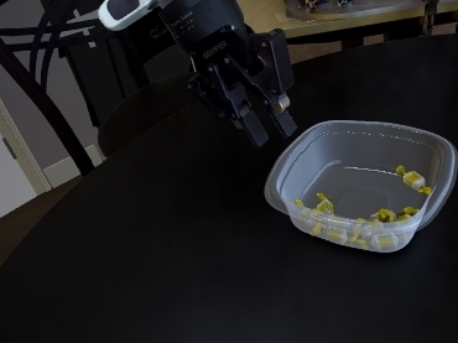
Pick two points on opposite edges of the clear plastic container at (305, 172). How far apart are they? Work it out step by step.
True span ≈ 17.3 cm
Edges: (273, 165), (446, 200)
Apparent span = √((446 − 273)² + (200 − 165)²) = 177 px
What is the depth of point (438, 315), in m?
0.427
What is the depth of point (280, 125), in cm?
51.8
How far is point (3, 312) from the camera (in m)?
0.531
